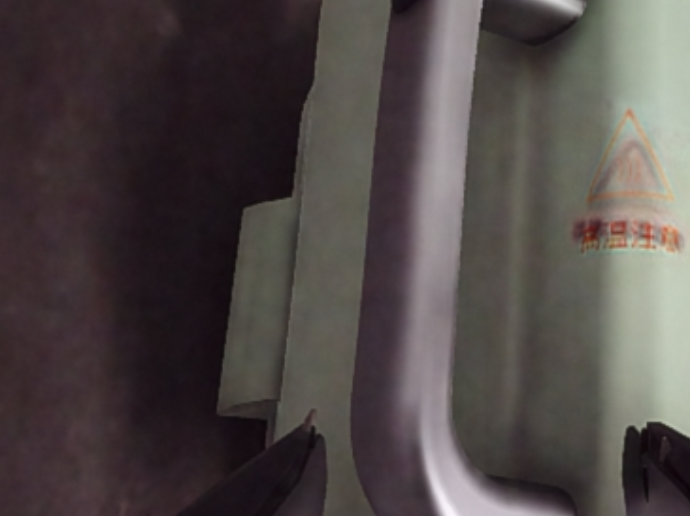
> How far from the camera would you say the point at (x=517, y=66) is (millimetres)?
197 mm
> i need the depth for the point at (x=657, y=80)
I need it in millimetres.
165 mm
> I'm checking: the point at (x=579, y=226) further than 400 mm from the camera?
No
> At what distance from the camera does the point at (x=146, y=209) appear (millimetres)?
366 mm
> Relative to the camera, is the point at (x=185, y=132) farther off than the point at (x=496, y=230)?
Yes
